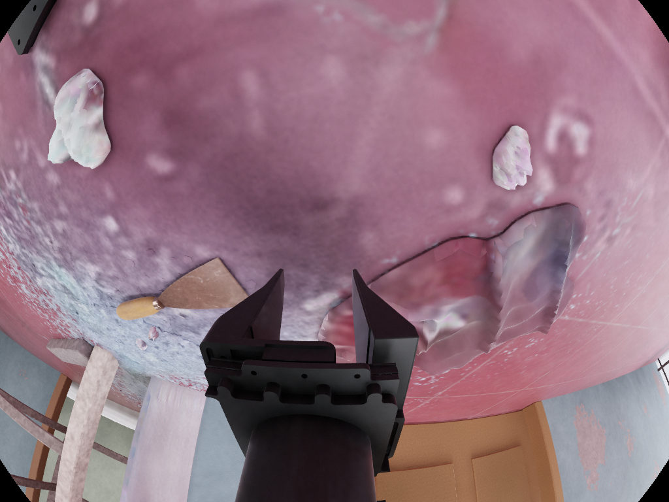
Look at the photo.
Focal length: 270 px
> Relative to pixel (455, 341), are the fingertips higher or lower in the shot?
Higher.
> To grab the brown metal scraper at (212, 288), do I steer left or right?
Left.
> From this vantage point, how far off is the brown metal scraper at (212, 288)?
26.9 centimetres.
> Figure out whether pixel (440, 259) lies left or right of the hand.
Right.
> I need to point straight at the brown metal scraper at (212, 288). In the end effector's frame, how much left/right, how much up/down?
11.9 centimetres to the left / 4.8 centimetres down.
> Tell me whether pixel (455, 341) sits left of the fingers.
No.
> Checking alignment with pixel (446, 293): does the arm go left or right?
Right.
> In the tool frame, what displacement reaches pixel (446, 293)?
12.2 centimetres to the right / 4.4 centimetres down / 5.3 centimetres forward.
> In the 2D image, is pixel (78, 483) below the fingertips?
Yes.
